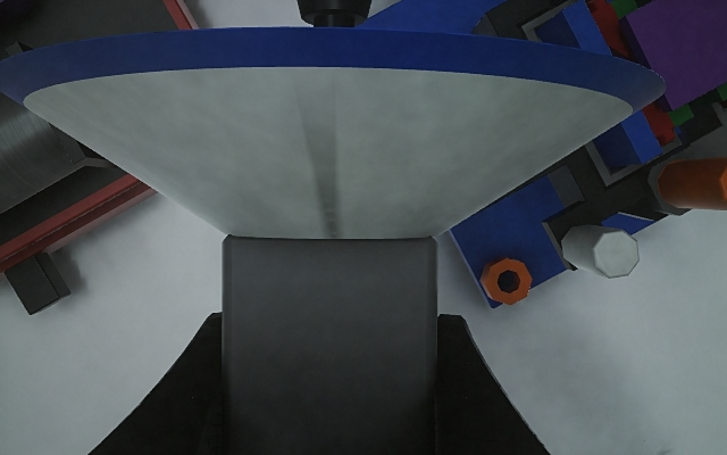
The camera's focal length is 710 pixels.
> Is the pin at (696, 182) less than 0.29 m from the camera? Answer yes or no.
yes
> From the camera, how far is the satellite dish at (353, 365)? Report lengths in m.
Looks like 0.111 m.
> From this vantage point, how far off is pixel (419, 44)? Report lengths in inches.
Approximately 2.8 in.
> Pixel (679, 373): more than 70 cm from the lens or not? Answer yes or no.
no
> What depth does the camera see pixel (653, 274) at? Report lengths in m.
Looks like 0.348 m.
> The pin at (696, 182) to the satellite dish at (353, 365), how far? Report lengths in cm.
Best guess: 13.4 cm.
